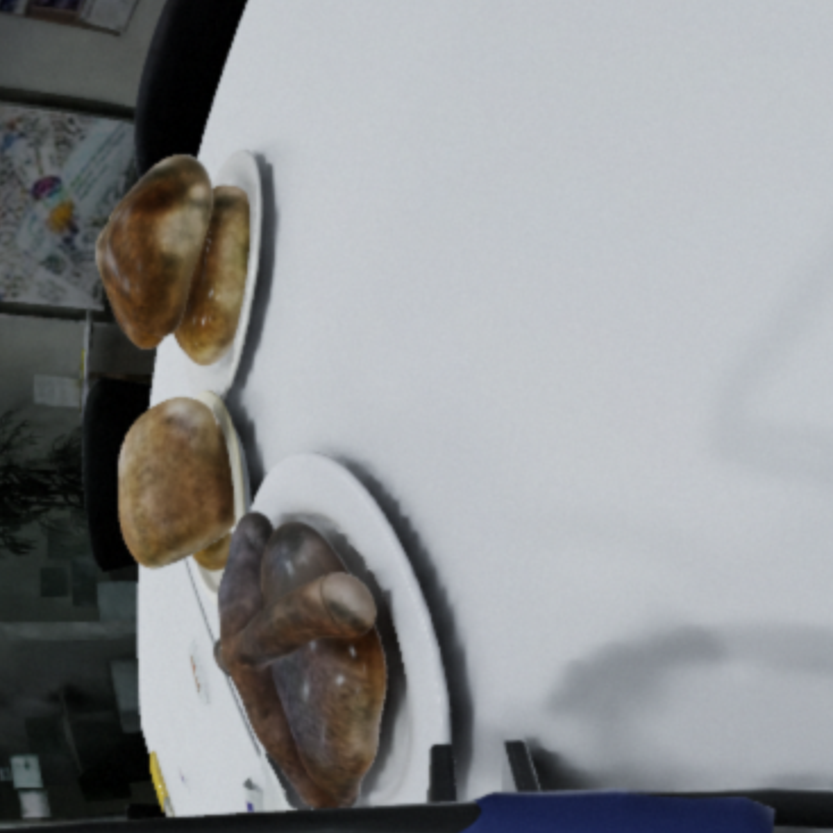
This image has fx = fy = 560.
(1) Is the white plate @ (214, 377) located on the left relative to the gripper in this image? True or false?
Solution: true
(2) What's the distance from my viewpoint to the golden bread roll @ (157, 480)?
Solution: 281 mm
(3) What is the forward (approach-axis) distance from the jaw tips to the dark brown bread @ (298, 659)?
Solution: 52 mm
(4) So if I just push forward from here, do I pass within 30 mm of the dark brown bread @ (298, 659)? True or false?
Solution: false
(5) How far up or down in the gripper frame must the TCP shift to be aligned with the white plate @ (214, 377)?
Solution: 138 mm up
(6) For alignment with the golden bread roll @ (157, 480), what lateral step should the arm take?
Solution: 164 mm left
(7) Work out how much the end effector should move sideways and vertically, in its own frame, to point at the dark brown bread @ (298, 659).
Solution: 64 mm left and 14 mm up
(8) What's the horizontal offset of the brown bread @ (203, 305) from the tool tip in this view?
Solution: 152 mm left
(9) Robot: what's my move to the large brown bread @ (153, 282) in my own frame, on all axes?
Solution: 172 mm left, 185 mm up and 137 mm forward
